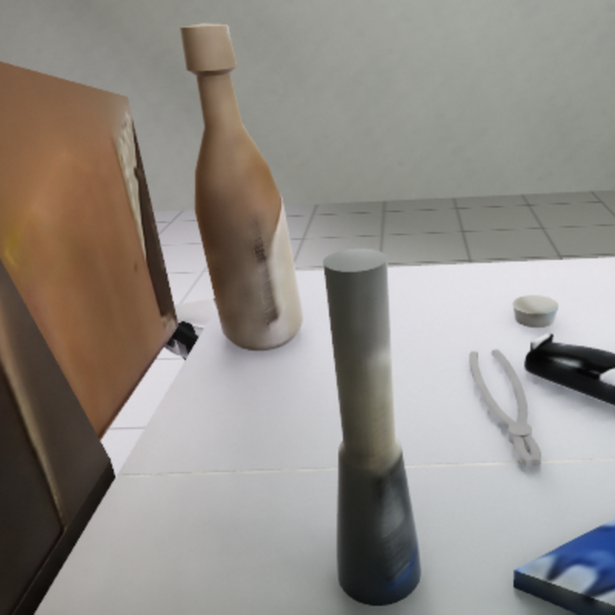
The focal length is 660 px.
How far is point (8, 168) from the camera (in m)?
0.456
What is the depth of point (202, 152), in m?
0.598
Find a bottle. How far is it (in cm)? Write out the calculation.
Position in the image: (232, 222)
Endpoints: (202, 23), (267, 350)
Span in the image = √((267 − 202)² + (350 − 23)²) = 333 px
Actual span ≈ 29.7 cm
Distance from the camera = focal length × actual span ÷ span in the image = 660 × 29.7 ÷ 333 = 58.9 cm
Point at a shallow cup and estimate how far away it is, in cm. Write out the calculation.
Position in the image: (528, 309)
Endpoints: (513, 311), (556, 311)
Span in the image = 556 − 513 = 43 px
Actual span ≈ 4.2 cm
Distance from the camera = focal length × actual span ÷ span in the image = 660 × 4.2 ÷ 43 = 64.5 cm
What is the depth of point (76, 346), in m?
0.532
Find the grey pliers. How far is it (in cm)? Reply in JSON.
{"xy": [518, 437], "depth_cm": 49.3}
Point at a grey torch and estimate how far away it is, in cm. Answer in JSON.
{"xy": [371, 463], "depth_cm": 34.1}
